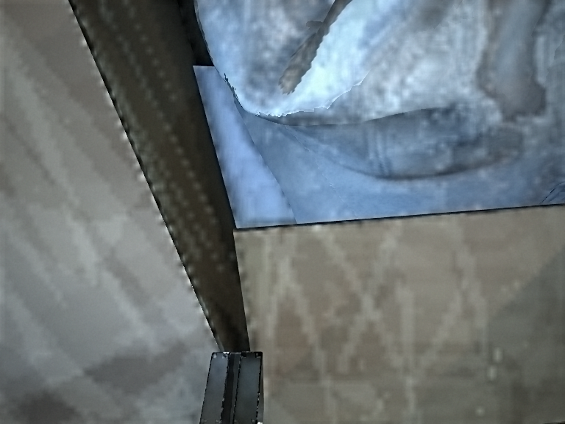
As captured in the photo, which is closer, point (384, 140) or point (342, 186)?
point (384, 140)

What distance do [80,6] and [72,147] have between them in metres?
0.03

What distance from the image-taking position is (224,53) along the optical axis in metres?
0.15

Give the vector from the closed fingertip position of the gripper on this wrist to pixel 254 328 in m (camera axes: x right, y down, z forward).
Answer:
(0.003, -0.009, 0.022)

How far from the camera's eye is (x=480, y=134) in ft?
0.51

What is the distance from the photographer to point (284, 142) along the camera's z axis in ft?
0.68

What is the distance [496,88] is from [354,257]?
0.07 metres

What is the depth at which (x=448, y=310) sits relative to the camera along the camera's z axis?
138 millimetres

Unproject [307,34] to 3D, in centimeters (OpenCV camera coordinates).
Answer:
(0.8, -5.8, 14.5)

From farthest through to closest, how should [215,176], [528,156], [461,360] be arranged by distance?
1. [215,176]
2. [528,156]
3. [461,360]

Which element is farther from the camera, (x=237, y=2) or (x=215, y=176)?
(x=215, y=176)

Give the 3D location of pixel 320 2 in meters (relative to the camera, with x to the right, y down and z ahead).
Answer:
(0.013, -0.074, 0.155)

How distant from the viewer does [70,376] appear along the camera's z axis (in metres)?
0.13

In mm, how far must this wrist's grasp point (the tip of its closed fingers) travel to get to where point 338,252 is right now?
45

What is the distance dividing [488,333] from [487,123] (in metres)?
0.07

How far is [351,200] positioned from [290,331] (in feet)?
0.28

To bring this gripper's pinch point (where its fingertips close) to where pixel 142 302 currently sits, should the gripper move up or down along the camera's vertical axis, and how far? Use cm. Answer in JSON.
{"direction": "up", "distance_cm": 1.9}

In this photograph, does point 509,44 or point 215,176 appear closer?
point 509,44

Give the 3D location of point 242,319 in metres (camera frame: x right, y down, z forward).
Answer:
(-0.018, 0.048, 0.195)

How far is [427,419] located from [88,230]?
14.0 cm

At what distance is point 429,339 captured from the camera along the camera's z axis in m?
0.14

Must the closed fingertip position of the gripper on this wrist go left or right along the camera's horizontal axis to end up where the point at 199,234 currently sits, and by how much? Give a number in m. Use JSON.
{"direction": "left", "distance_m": 0.018}

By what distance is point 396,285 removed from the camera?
132mm

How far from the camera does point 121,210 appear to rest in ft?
0.39

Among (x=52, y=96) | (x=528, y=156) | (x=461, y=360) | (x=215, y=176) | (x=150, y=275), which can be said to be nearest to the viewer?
(x=52, y=96)

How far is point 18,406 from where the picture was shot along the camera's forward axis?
0.13 meters

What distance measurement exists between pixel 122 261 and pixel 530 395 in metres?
0.15
